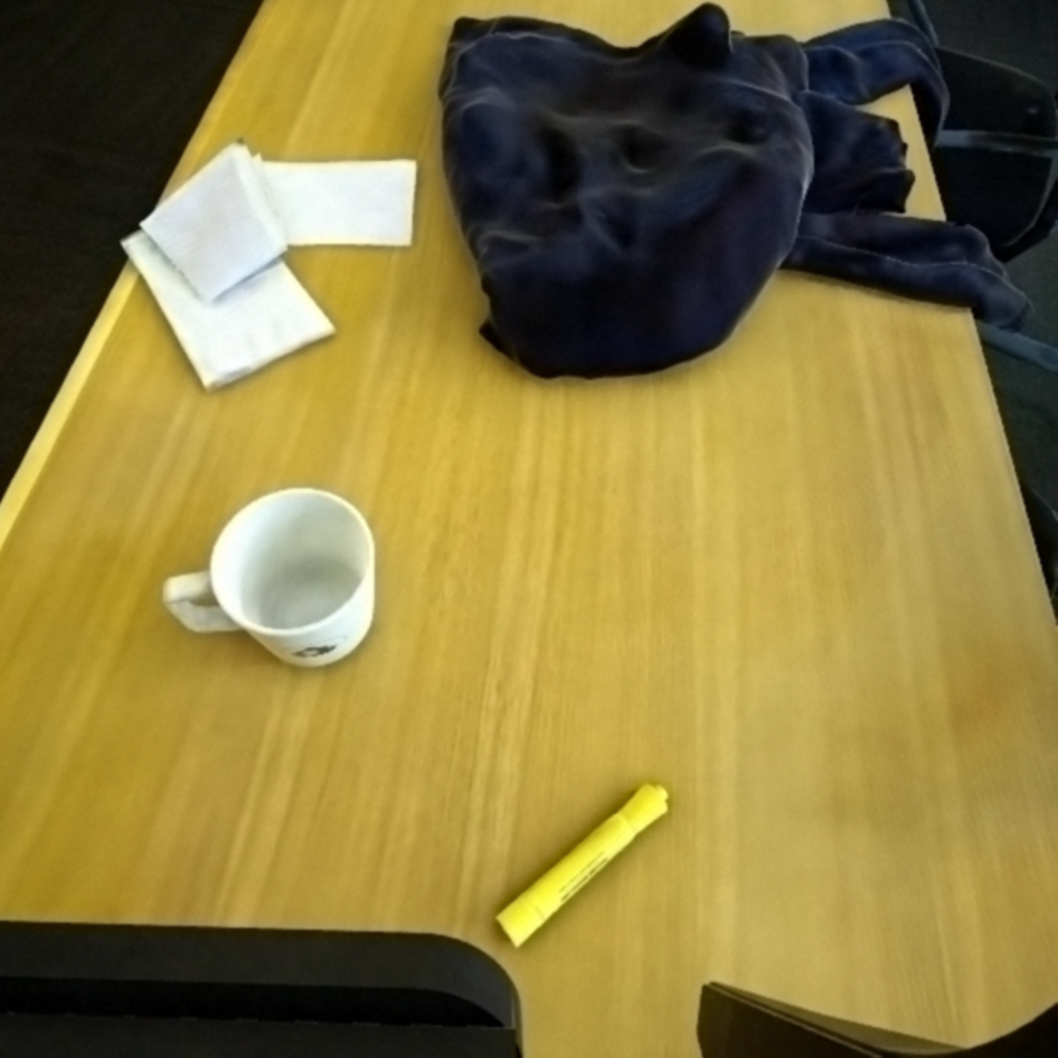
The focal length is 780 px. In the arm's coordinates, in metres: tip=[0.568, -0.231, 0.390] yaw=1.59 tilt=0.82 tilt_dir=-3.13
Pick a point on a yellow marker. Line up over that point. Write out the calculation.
Yellow marker: at (552, 896)
Where the gripper would land: (475, 971)
Offset right in the picture ≈ 0.042 m
Offset up in the picture ≈ 0.036 m
Picture right, in the arm's axes = (cos(yaw), sin(yaw)) = (cos(1.59), sin(1.59)) = (-0.019, 1.000)
Picture up, in the arm's axes = (-sin(yaw), cos(yaw)) = (-1.000, -0.019)
Move = offset right × picture right + offset up × picture up = 0.042 × (-0.019, 1.000) + 0.036 × (-1.000, -0.019) = (-0.037, 0.041) m
New position = tip + move = (0.568, -0.231) + (-0.037, 0.041) = (0.531, -0.190) m
Distance to move = √((-0.037)² + 0.041²) = 0.055 m
Lined up already (within 0.02 m)? 0.055 ≥ 0.02, so no
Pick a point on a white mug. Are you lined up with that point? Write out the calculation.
White mug: at (308, 570)
Where the gripper would land: (475, 971)
Offset right in the picture ≈ -0.123 m
Offset up in the picture ≈ 0.233 m
Picture right, in the arm's axes = (cos(yaw), sin(yaw)) = (cos(1.59), sin(1.59)) = (-0.019, 1.000)
Picture up, in the arm's axes = (-sin(yaw), cos(yaw)) = (-1.000, -0.019)
Move = offset right × picture right + offset up × picture up = -0.123 × (-0.019, 1.000) + 0.233 × (-1.000, -0.019) = (-0.231, -0.127) m
New position = tip + move = (0.568, -0.231) + (-0.231, -0.127) = (0.337, -0.358) m
Distance to move = √((-0.231)² + (-0.127)²) = 0.264 m
Lined up (within 0.02 m)? 0.264 ≥ 0.02, so no
